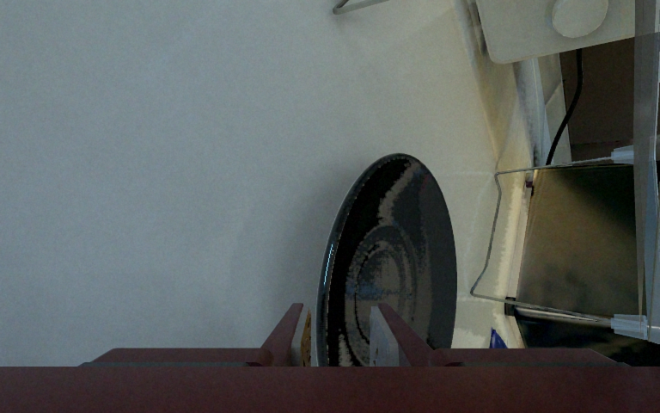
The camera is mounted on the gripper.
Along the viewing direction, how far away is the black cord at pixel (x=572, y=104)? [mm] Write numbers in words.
six hundred seventy-six millimetres
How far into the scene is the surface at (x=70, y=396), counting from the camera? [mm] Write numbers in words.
thirty-eight millimetres
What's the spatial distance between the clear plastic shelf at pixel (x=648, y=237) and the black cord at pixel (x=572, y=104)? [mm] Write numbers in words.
four hundred four millimetres
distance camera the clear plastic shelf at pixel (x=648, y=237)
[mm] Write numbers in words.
three hundred fifty-one millimetres
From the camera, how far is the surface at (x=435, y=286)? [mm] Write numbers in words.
two hundred sixty-four millimetres
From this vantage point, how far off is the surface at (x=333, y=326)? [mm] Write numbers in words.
one hundred seventy-three millimetres
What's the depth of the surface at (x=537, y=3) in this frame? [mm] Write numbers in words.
three hundred fifty-six millimetres
